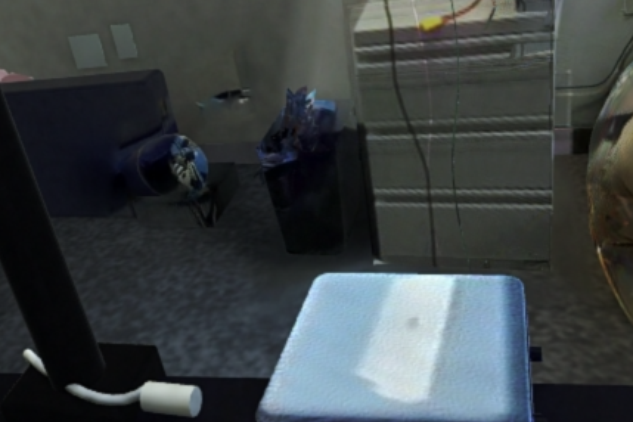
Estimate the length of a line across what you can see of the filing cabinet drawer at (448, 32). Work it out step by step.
True size ≈ 37.7 cm
Endpoints: (351, 43), (550, 21)
Apparent size = √((550 - 351)² + (43 - 21)²) = 200 px
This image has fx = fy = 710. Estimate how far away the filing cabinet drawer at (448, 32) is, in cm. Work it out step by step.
Distance = focal length · true size / apparent size = 710 · 37.7 / 200 = 133.8 cm
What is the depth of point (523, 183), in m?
1.508
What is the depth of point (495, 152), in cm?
149.8
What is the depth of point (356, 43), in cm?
149.3
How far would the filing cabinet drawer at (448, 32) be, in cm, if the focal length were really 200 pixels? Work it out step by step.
Distance = focal length · true size / apparent size = 200 · 37.7 / 200 = 37.7 cm
